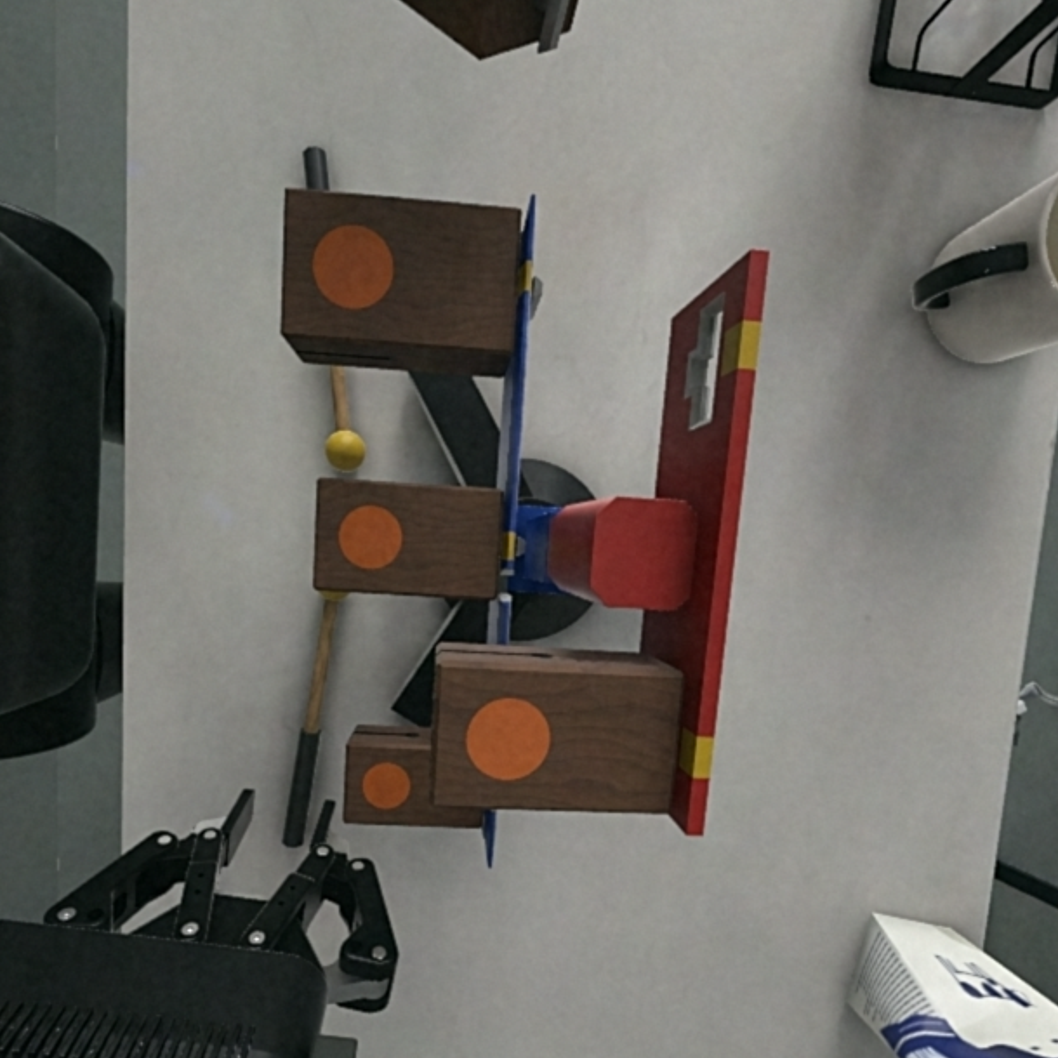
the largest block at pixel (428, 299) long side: 92 mm
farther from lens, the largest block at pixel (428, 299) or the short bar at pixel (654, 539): the largest block
